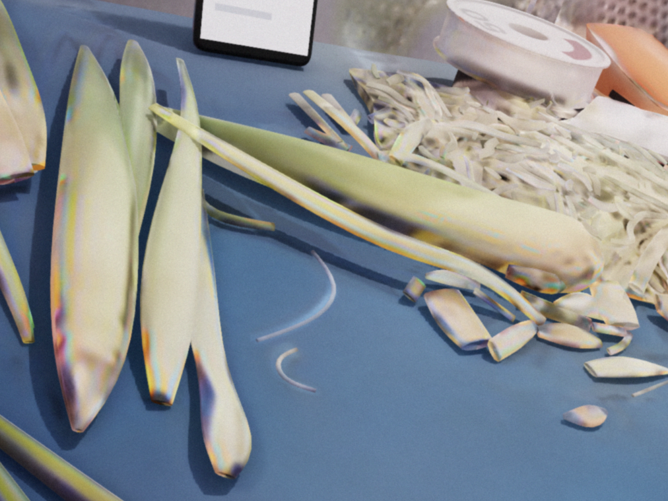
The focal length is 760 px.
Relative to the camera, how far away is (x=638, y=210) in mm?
384

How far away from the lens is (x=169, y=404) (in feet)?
0.688

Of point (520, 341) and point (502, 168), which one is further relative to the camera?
point (502, 168)

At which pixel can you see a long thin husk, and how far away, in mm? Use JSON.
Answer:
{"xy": [305, 200], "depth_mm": 300}

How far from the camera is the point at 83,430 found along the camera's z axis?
0.190 m

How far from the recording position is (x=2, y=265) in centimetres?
23.6

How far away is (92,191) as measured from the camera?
0.846 ft

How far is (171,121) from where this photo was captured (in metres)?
0.318

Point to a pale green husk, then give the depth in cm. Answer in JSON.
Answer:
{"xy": [117, 171], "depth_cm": 27.6}

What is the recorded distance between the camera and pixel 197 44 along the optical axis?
0.447 metres

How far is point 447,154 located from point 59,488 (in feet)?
0.900

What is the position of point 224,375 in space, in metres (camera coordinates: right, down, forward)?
(-0.032, 0.036, 0.220)

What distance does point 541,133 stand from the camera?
43.8cm

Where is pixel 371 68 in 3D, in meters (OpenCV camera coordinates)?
(0.023, -0.112, 0.468)

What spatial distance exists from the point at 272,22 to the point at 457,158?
15.1cm

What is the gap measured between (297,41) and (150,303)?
28.3cm

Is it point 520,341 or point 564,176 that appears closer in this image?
point 520,341

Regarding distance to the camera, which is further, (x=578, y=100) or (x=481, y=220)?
(x=578, y=100)

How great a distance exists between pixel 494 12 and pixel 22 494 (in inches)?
17.55

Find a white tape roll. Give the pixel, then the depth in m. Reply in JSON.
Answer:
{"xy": [487, 30], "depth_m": 0.457}
